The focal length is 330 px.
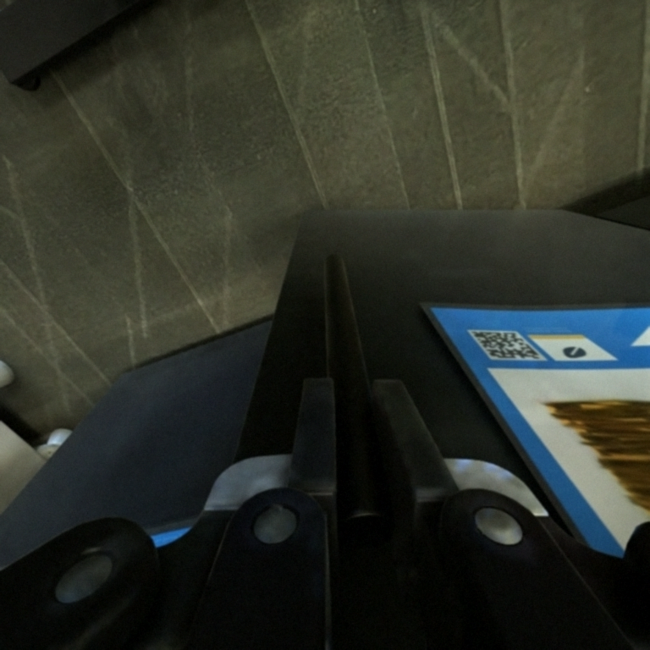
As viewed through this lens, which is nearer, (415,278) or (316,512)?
(316,512)

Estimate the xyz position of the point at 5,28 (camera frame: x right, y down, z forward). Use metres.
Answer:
(-0.433, -0.402, 0.443)

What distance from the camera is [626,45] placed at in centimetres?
49.4

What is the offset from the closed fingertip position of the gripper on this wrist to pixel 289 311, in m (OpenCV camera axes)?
(-0.030, -0.032, 0.125)

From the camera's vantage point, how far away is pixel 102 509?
1.199 ft

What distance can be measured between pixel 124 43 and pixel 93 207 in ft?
0.849

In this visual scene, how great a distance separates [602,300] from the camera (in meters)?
0.225

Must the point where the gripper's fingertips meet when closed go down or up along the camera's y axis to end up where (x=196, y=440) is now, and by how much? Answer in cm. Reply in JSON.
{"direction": "down", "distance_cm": 12.1}

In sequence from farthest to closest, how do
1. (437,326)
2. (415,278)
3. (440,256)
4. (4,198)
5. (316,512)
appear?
(4,198) > (440,256) > (415,278) > (437,326) > (316,512)

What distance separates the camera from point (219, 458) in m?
0.366

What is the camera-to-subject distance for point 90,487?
1.336ft

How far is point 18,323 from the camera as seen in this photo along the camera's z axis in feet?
2.267

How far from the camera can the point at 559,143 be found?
0.554m

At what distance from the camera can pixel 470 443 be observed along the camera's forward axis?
0.114m

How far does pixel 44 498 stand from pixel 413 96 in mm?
779

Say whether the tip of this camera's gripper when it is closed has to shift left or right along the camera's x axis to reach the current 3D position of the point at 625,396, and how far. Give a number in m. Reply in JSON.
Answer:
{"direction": "right", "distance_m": 0.114}

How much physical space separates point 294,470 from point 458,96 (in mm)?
645

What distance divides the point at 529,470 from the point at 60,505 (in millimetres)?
518

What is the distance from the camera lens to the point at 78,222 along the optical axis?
0.596 meters

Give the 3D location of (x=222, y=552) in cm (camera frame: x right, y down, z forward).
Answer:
(-1.1, 2.3, 3.4)

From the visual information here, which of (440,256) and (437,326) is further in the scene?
(440,256)

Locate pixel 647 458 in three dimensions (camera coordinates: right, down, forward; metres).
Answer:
(0.104, 0.043, 0.106)

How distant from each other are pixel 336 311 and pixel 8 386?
996mm

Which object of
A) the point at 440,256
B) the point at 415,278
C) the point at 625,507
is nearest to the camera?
the point at 625,507

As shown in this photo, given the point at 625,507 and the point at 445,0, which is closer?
the point at 625,507

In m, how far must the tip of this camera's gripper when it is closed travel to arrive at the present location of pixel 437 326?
0.115

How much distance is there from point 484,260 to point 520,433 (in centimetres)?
23.1
